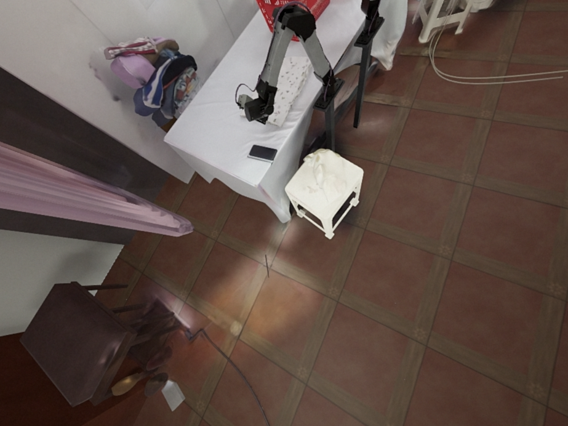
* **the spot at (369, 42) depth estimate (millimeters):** 1044
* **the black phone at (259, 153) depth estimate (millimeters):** 1026
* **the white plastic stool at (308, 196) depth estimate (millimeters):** 1112
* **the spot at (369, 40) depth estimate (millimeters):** 1044
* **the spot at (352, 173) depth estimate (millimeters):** 1082
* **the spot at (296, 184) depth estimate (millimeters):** 1151
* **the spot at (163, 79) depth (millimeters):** 1269
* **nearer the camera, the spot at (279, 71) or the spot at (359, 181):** spot at (279, 71)
